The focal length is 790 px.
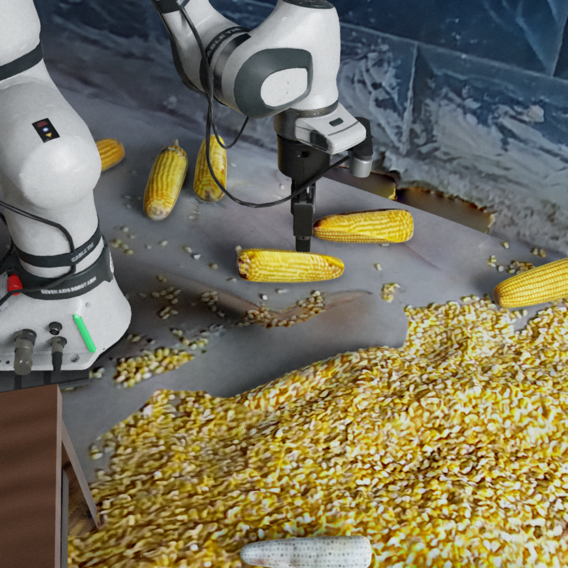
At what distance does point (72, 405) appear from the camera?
108.0cm

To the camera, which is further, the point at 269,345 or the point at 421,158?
the point at 421,158

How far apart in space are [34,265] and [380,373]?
0.472m

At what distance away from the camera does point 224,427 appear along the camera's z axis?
1.034 m

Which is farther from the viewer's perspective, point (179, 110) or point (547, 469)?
point (179, 110)

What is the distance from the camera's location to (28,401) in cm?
80.0

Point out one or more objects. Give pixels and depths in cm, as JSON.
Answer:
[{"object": "yellow corn ear", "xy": [171, 160], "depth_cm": 138.8}]

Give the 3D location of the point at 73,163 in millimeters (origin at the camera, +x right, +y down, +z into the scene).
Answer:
(-221, -127, 829)

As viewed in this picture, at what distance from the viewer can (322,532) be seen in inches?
34.26

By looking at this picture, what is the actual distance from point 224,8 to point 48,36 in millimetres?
474

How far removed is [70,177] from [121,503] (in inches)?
15.45

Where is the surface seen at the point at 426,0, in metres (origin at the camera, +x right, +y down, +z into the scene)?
(0.200, -0.397, 1.107)

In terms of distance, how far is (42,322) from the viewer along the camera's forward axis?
1051mm

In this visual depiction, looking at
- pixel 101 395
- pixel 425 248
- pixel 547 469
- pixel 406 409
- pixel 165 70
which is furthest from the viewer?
pixel 165 70

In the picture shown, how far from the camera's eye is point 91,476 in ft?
3.288

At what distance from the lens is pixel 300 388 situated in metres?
1.055

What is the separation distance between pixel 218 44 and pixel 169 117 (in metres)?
0.618

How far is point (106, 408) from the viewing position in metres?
1.076
